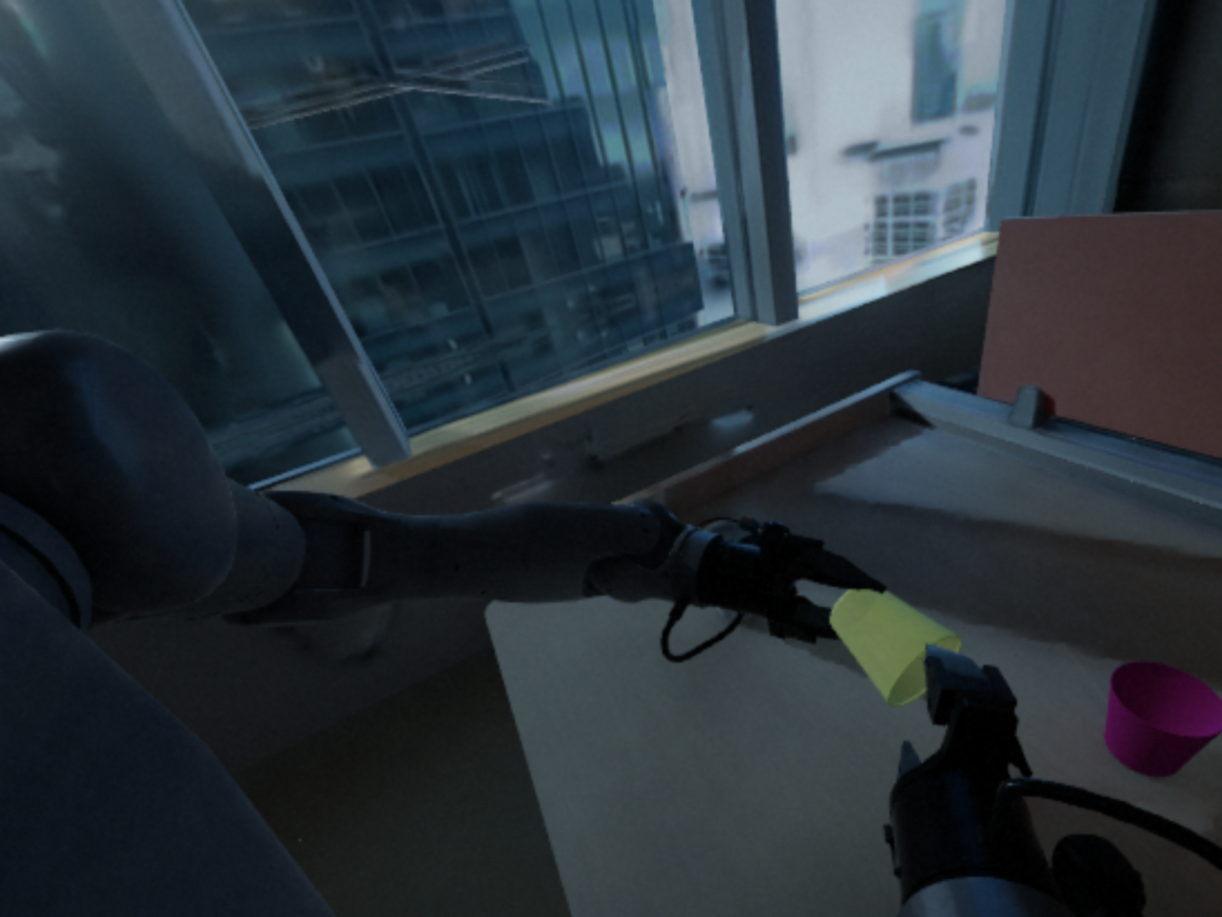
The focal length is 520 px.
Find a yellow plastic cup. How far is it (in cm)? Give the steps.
Location: (868, 625)
Edges: (863, 668), (913, 607)
Size in pixels = √((913 - 863)² + (668 - 607)²) = 79 px
Real size ≈ 6.4 cm
Distance = focal length · real size / size in pixels = 520 · 6.4 / 79 = 42.1 cm
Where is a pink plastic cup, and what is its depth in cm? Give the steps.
Location: (1149, 706)
Edges: (1114, 756), (1194, 676)
Size in pixels = √((1194 - 1114)² + (756 - 676)²) = 113 px
Real size ≈ 10.0 cm
Distance = focal length · real size / size in pixels = 520 · 10.0 / 113 = 46.0 cm
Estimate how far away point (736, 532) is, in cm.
68.0
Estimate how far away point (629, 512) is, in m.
0.533
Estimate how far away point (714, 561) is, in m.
0.496
